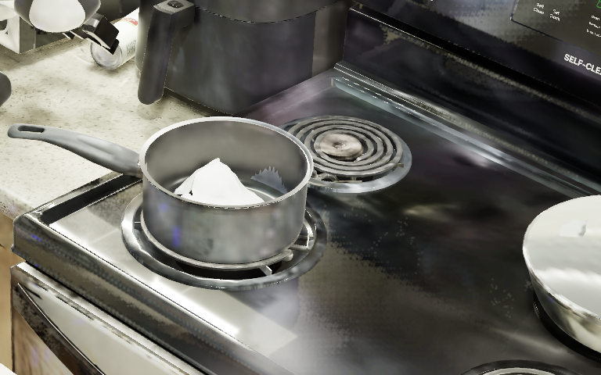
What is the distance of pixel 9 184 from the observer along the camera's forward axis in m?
2.035

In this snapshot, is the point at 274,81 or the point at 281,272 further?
the point at 274,81

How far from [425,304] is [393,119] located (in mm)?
408

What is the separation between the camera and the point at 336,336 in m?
1.733

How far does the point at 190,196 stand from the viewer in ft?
6.127

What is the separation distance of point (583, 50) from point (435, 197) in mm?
245

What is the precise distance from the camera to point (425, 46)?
2.129 m

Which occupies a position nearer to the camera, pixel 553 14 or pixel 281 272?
pixel 281 272

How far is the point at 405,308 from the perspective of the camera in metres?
1.784

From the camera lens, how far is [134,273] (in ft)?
5.919

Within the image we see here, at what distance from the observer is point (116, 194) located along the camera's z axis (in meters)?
1.939

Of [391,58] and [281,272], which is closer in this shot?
[281,272]

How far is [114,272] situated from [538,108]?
58.8 cm

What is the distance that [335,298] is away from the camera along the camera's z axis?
1.791m

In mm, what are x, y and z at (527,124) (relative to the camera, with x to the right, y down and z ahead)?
(281, -78, 2063)

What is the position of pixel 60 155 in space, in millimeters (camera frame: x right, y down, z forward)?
(-304, -41, 2105)

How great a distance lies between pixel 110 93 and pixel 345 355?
0.697m
